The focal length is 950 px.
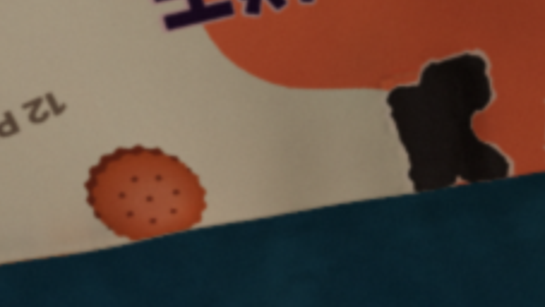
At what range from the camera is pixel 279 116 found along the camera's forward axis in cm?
18.2

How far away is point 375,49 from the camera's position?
178 millimetres

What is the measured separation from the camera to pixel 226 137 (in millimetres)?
183

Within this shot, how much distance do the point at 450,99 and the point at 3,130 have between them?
0.09m

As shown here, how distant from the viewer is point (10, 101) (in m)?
0.18

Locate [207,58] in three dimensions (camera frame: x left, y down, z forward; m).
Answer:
(0.012, -0.018, 0.179)

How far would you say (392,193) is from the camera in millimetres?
185

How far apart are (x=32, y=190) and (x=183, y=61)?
0.129ft

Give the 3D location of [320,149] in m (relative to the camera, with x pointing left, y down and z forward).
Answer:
(-0.009, -0.001, 0.183)

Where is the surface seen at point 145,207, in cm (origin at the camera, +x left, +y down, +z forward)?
(2.5, 1.0, 18.7)

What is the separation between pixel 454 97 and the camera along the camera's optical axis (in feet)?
0.60

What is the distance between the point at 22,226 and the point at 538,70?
0.340 feet

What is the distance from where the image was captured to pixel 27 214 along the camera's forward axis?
18.8 centimetres

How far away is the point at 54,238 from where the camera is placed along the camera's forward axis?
0.19 meters

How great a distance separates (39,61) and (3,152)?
0.02m

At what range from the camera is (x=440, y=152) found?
0.19 metres

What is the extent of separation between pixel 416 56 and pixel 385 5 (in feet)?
0.04

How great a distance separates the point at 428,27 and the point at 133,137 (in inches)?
2.35
